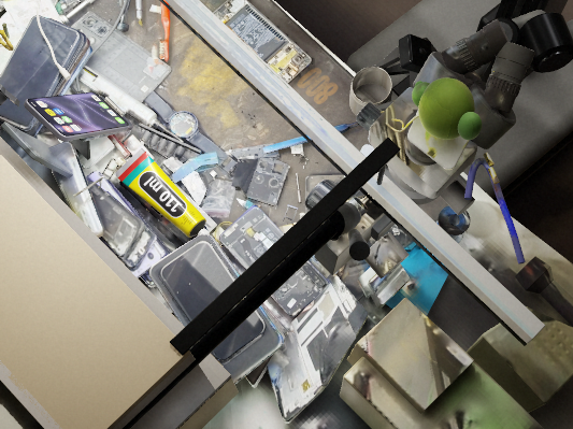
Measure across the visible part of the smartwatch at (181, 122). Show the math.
Actual size ≈ 17.0 cm
Endpoints: (151, 92), (231, 172)
Size in the image = √((231 - 151)² + (172 - 92)²) = 113 px
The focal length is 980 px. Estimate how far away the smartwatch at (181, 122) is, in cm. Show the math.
Distance = focal length × actual size / size in the image = 980 × 17.0 / 113 = 147.4 cm
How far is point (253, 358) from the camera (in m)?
1.245
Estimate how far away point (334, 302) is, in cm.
131.1
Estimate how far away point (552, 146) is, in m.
2.264
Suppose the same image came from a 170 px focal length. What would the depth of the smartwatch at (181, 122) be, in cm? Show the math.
Distance = focal length × actual size / size in the image = 170 × 17.0 / 113 = 25.6 cm
